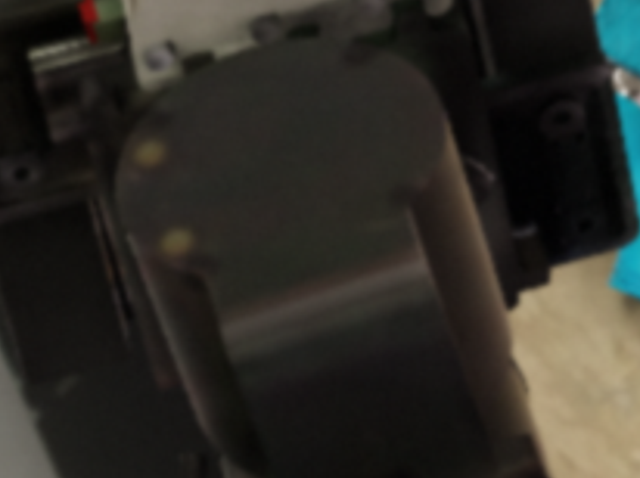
Find the distance between the spot at pixel column 629, row 26 and the camera.
a) 0.901 meters b) 1.416 meters c) 0.365 meters d) 0.573 meters
Answer: b) 1.416 meters
The spot at pixel column 551, row 321: more than 2.8 meters from the lens or not?
a) Yes b) No
Answer: b) No
How far away does the spot at pixel column 433, row 464 sit from the point where this was shot?
a) 1.296 meters b) 0.903 meters
Answer: b) 0.903 meters
Next: the spot at pixel column 274, row 308 or the spot at pixel column 458, row 141, which is closer to the camera?
a) the spot at pixel column 274, row 308 b) the spot at pixel column 458, row 141
Answer: a) the spot at pixel column 274, row 308
ok so the spot at pixel column 501, row 172 and the spot at pixel column 632, row 1, which one is further away from the camera in this shot
a) the spot at pixel column 632, row 1 b) the spot at pixel column 501, row 172
Answer: a) the spot at pixel column 632, row 1
